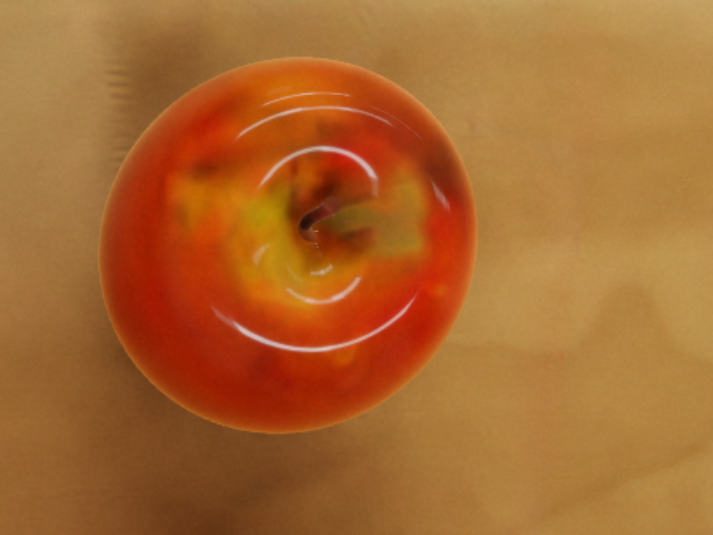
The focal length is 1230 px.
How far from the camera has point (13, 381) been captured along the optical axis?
0.936 ft

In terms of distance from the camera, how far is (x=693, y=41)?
0.358m

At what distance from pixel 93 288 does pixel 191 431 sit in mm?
41

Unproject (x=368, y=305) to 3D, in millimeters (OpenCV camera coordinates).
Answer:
(2, 7, 229)

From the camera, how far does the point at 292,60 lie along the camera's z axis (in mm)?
242

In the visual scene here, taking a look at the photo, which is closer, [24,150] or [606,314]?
[24,150]

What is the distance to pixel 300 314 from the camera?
0.226m

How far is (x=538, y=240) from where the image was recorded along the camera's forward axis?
331mm

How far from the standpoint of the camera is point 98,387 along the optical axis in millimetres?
290

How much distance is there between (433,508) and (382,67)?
0.381ft

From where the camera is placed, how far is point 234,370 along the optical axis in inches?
8.87

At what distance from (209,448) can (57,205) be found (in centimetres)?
6.8

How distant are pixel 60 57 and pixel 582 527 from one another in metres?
0.178

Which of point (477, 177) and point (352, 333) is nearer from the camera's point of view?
point (352, 333)

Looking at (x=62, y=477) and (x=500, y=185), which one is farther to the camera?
(x=500, y=185)

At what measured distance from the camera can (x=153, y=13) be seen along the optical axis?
0.312 m

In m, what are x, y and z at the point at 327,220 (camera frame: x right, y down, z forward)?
(-0.006, -0.009, 0.235)
